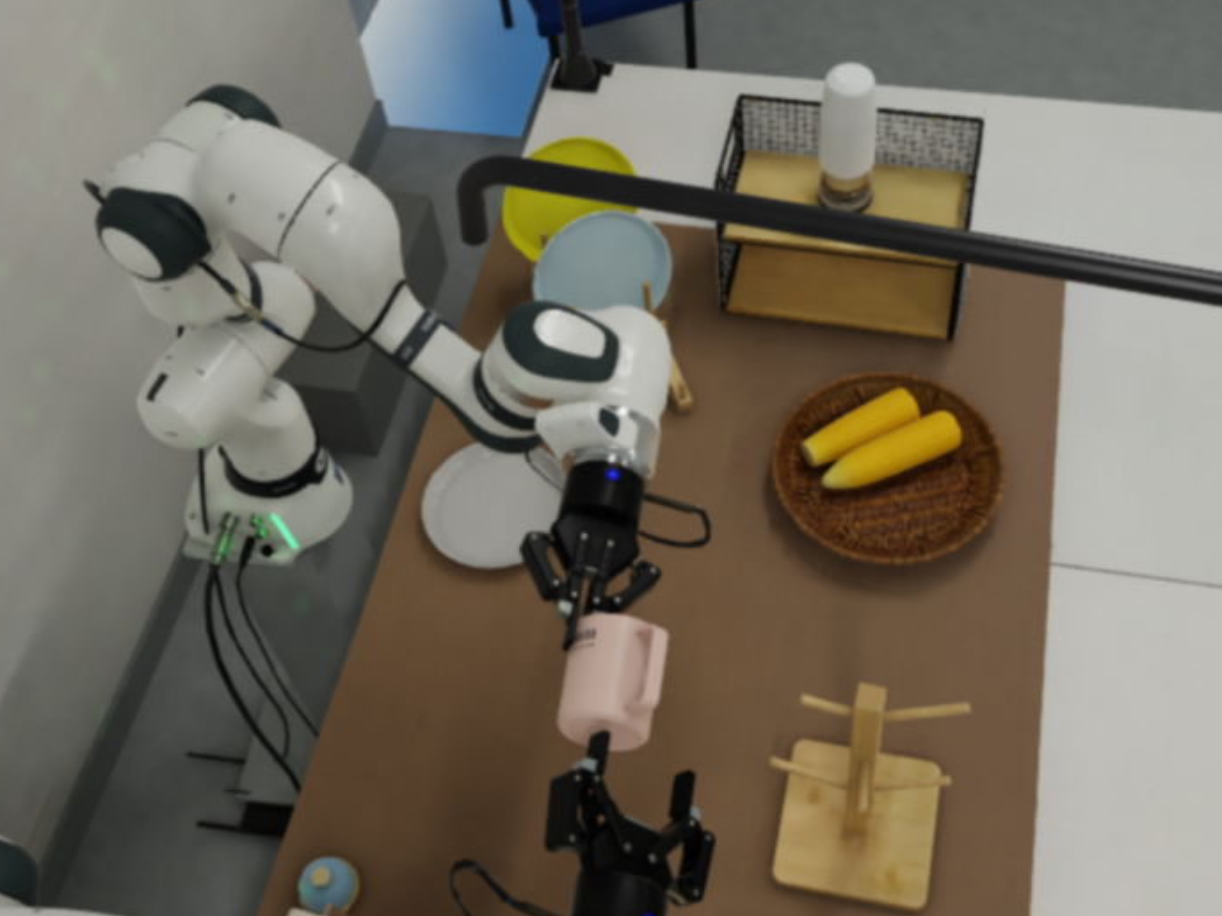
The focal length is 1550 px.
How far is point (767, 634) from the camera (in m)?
1.81
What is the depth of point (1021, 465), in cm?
191.6
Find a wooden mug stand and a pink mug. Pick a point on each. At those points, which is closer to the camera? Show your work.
Wooden mug stand: pixel (870, 801), depth ~ 155.9 cm
Pink mug: pixel (612, 667), depth ~ 130.8 cm
Comparison: 130.8 < 155.9
Closer: pink mug
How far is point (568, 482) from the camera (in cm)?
142.7
